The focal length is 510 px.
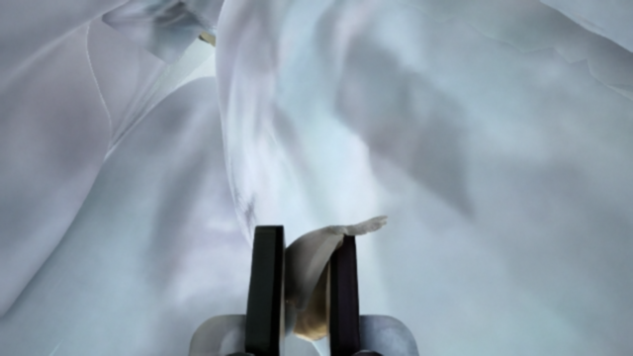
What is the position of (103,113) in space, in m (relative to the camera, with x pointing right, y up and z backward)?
(-0.115, 0.035, -0.276)

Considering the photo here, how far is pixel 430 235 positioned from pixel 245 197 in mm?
113

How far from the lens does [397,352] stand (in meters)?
0.104

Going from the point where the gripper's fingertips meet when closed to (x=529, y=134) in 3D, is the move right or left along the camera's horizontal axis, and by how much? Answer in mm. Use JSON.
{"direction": "right", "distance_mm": 62}

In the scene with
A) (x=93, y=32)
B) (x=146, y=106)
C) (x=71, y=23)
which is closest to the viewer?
(x=71, y=23)

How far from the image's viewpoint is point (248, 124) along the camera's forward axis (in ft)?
0.826

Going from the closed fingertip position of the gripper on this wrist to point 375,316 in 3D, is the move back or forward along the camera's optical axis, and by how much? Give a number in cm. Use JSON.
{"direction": "back", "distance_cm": 2.5}

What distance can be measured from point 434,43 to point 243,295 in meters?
0.144

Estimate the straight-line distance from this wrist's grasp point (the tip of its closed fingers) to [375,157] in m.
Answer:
0.066

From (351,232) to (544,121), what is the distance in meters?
0.061

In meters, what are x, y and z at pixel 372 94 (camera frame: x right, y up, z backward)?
(0.021, 0.032, -0.192)

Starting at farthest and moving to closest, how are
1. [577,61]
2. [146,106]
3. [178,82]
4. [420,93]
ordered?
[178,82] > [146,106] > [420,93] > [577,61]

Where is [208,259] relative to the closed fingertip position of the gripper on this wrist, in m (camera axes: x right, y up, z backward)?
(-0.052, -0.022, -0.119)

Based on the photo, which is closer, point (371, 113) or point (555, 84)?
point (555, 84)

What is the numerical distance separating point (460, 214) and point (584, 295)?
4.2 cm

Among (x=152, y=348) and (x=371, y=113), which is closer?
(x=371, y=113)

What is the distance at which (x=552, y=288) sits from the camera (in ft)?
0.473

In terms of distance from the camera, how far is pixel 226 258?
25.5cm

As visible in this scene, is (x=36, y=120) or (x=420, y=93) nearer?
(x=420, y=93)

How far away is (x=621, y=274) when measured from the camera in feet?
0.421

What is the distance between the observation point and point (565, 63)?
0.442 feet

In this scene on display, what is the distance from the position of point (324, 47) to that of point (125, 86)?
174mm

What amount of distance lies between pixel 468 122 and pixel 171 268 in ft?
0.532

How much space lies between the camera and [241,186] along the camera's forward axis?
26.1 centimetres

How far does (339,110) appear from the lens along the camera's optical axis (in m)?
0.205

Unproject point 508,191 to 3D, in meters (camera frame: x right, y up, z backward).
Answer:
(0.057, -0.004, -0.151)

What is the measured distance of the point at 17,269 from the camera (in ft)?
0.699
